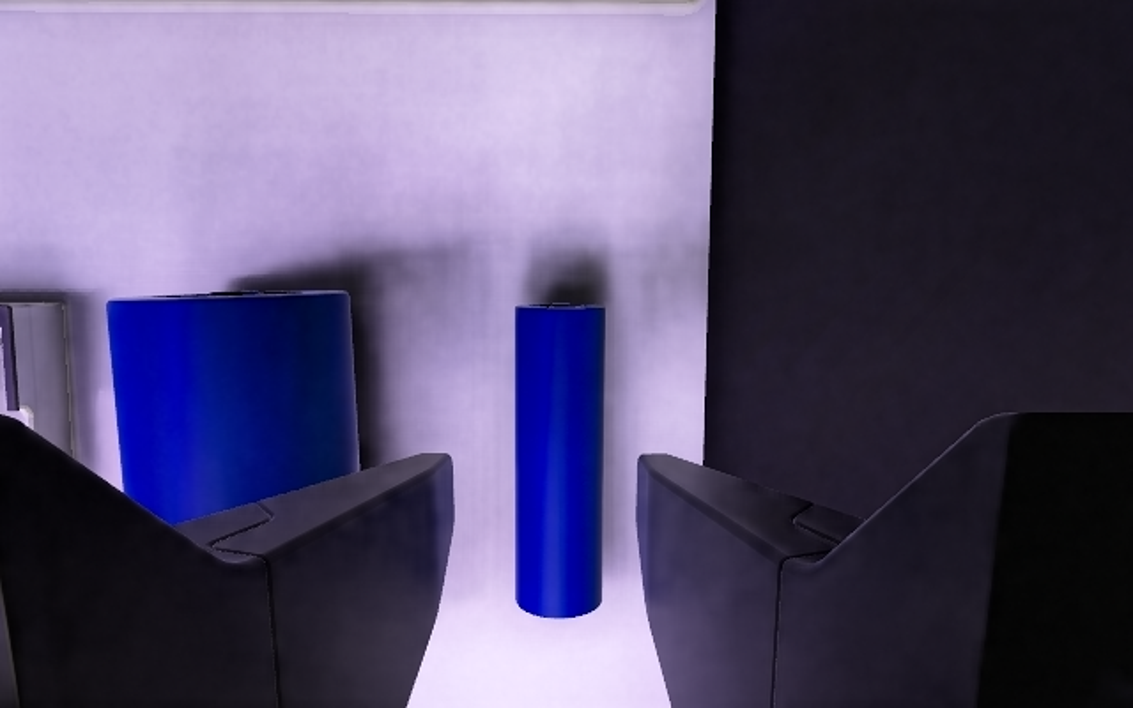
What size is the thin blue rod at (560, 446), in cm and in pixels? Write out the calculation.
True size ≈ 5.0 cm
Opposite edges: (560, 303), (560, 619)
Size in the image = 619 - 303 = 316 px
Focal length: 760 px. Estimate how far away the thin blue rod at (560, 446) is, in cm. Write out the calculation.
Depth = focal length * true size / size in the image = 760 * 5.0 / 316 = 12.0 cm
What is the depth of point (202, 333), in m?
0.097
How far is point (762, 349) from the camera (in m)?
0.136
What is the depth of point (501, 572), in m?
0.134
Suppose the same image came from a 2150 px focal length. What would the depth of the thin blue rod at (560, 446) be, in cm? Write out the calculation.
Depth = focal length * true size / size in the image = 2150 * 5.0 / 316 = 34.0 cm
